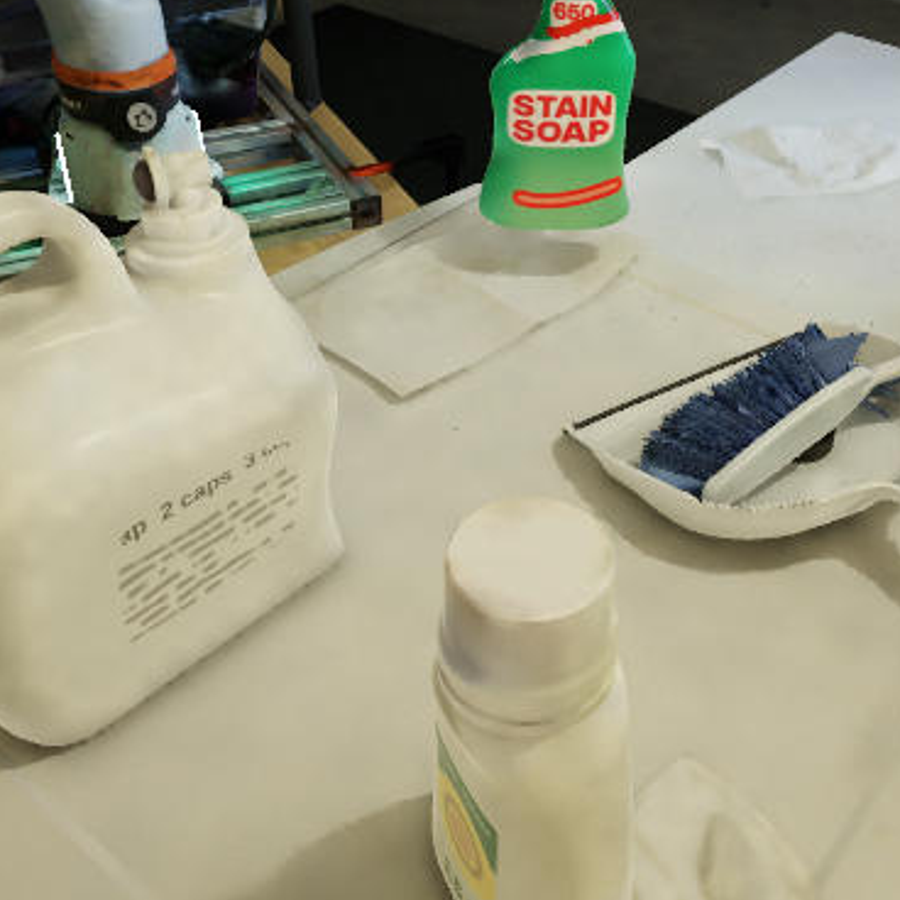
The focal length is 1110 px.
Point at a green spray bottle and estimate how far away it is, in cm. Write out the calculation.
Location: (585, 50)
Opposite edges: (491, 95), (630, 100)
Apparent size = √((630 − 491)² + (100 − 95)²) = 139 px
Physical size ≈ 10.4 cm
Distance from the camera = focal length × physical size / apparent size = 1110 × 10.4 / 139 = 83.1 cm
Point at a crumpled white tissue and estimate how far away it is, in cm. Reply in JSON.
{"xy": [830, 147], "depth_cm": 135.3}
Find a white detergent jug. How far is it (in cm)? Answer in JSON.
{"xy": [96, 558], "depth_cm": 50.9}
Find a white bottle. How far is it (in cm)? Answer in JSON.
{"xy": [549, 888], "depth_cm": 42.0}
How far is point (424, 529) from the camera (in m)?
0.701
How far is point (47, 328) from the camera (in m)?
0.506
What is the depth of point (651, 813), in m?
0.547
